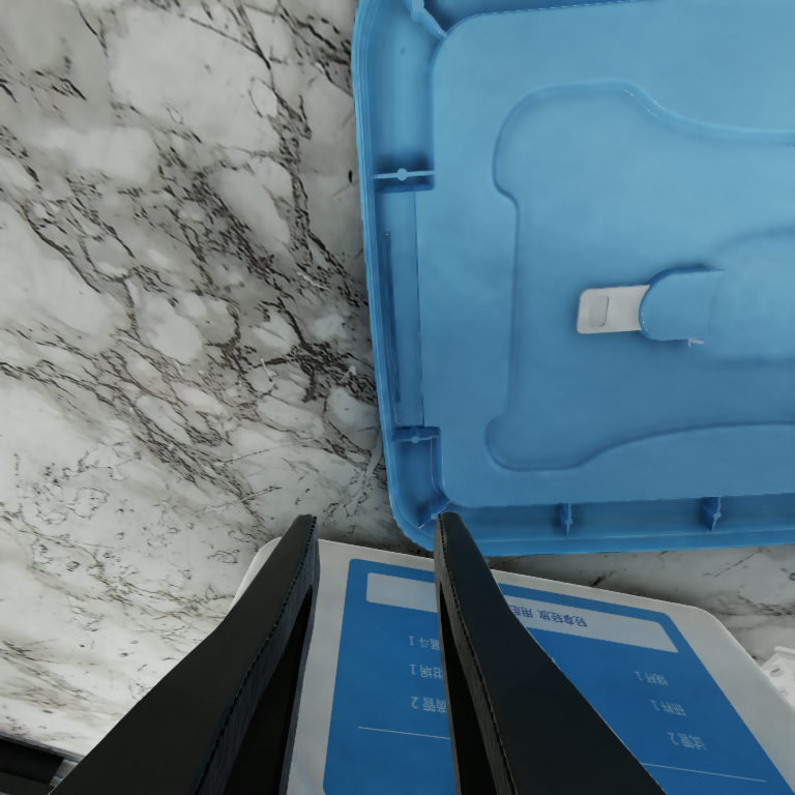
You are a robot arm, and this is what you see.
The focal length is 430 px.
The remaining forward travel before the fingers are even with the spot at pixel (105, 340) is one hundred nine millimetres.
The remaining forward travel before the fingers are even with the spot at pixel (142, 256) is one hundred fifteen millimetres.
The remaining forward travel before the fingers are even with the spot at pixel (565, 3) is one hundred twenty-three millimetres.
